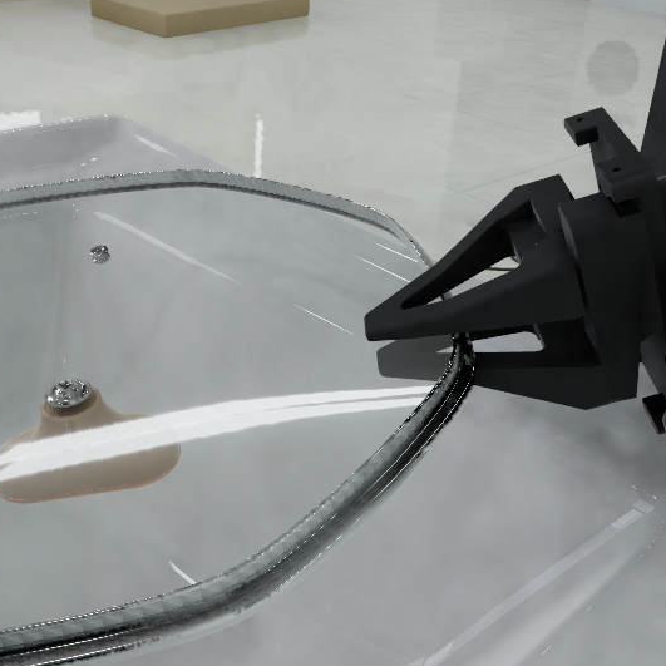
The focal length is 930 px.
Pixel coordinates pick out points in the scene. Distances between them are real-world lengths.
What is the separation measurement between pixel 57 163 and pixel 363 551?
32.8 cm

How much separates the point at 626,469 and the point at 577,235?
4.83 inches

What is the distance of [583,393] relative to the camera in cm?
31.4

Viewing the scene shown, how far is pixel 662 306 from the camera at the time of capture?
29.7 centimetres

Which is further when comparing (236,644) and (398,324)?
(236,644)

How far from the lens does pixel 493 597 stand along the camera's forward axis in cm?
39.7

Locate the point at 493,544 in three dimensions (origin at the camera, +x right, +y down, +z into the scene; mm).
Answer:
(69, 91, 399)

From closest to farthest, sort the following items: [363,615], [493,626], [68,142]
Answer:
1. [493,626]
2. [363,615]
3. [68,142]

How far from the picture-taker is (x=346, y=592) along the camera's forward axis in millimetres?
445

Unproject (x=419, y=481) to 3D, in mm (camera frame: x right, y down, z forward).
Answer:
(39, 67, 422)

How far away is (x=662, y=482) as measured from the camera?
35.5cm

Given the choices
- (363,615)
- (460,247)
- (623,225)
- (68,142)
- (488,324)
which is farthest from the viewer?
(68,142)

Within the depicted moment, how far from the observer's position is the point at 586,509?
14.59 inches

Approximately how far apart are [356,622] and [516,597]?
0.281ft

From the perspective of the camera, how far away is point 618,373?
31.1 cm

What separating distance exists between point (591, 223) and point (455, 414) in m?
0.07

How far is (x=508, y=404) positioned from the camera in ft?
1.30

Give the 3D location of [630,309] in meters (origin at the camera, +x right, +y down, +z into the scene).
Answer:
(0.096, -0.008, 0.299)

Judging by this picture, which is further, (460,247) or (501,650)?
(501,650)

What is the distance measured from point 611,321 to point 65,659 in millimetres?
191

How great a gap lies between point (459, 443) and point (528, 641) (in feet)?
0.31

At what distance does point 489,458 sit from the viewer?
39.9 cm

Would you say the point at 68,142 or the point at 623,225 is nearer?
the point at 623,225
